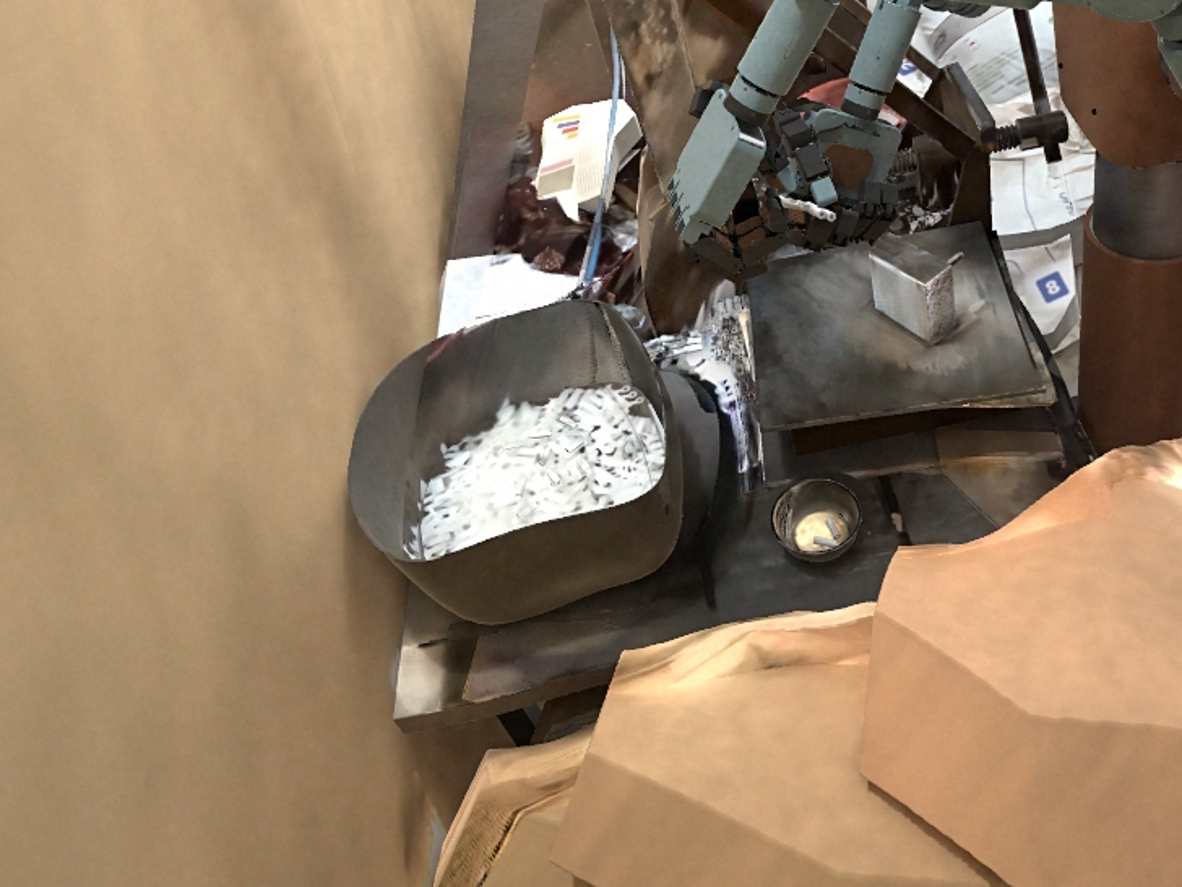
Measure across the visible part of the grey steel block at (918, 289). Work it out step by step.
True span ≈ 10.1 cm
Edge pixels: (871, 277), (954, 299)
Span in the image = √((954 - 871)² + (299 - 277)²) = 86 px
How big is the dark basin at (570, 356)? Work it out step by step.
True span ≈ 37.0 cm
Edge pixels: (357, 518), (675, 412)
Span in the image = √((675 - 357)² + (518 - 412)²) = 335 px
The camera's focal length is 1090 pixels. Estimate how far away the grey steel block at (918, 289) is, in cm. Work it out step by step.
Distance = focal length · true span / span in the image = 1090 · 10.1 / 86 = 128.0 cm
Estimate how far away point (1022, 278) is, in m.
2.275
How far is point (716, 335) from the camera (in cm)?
148.4
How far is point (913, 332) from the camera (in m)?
1.301
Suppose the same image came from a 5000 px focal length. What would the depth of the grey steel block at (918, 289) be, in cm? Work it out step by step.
Distance = focal length · true span / span in the image = 5000 · 10.1 / 86 = 587.2 cm
